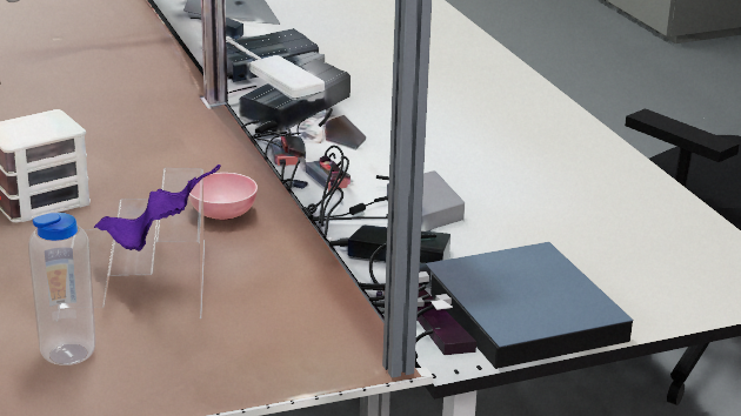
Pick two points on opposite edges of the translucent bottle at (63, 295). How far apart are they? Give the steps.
Real span ≈ 9.3 cm
Edge pixels: (33, 298), (92, 294)
Span in pixels = √((92 - 33)² + (298 - 294)²) = 59 px
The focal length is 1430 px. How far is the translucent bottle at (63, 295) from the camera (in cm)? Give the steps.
Distance = focal length · real span / span in pixels = 1430 · 9.3 / 59 = 225.4 cm
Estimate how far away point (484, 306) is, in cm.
240.4
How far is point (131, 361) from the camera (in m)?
2.315
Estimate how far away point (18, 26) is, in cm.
371.4
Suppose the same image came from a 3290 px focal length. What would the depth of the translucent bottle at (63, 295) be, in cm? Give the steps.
Distance = focal length · real span / span in pixels = 3290 · 9.3 / 59 = 518.6 cm
